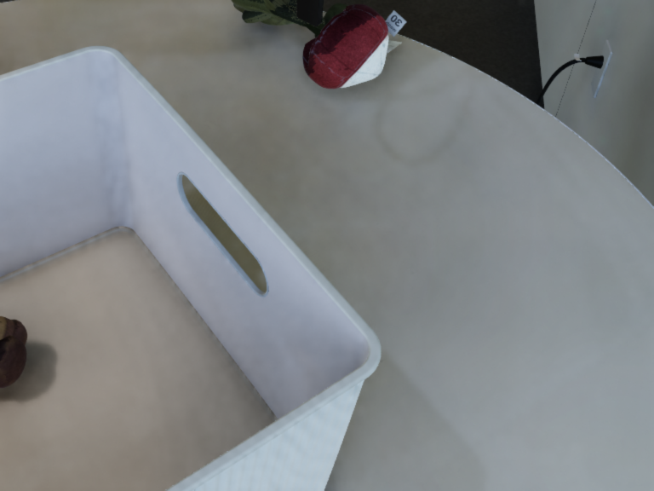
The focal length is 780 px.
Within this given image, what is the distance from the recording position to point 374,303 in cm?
57.1

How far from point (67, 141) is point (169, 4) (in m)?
0.34

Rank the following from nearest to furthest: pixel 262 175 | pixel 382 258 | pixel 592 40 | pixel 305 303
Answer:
pixel 305 303, pixel 382 258, pixel 262 175, pixel 592 40

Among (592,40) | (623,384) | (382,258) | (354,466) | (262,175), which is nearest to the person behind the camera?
(354,466)

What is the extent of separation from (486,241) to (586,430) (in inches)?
6.60

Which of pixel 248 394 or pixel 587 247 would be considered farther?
pixel 587 247

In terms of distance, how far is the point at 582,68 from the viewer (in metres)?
2.05

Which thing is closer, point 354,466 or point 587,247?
point 354,466

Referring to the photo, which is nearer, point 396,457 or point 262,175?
point 396,457

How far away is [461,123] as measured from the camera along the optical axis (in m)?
0.71

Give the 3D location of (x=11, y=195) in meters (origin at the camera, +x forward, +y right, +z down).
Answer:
(0.521, -0.210, -0.033)

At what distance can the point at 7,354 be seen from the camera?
0.47 meters

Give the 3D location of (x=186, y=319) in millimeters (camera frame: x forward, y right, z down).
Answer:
(548, -99, 52)

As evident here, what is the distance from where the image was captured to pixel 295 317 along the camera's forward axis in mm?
417

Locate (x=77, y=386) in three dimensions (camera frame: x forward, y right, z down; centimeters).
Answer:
(50.9, -16.2, 9.2)

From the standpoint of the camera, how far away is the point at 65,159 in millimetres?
529

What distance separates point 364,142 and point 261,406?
0.27 metres

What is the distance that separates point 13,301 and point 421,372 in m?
0.29

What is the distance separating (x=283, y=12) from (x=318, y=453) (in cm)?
48.1

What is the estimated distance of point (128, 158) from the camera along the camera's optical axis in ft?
1.78

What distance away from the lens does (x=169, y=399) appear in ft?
1.66

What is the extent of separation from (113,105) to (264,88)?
0.760 feet

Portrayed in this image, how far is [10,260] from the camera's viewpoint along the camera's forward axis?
554mm
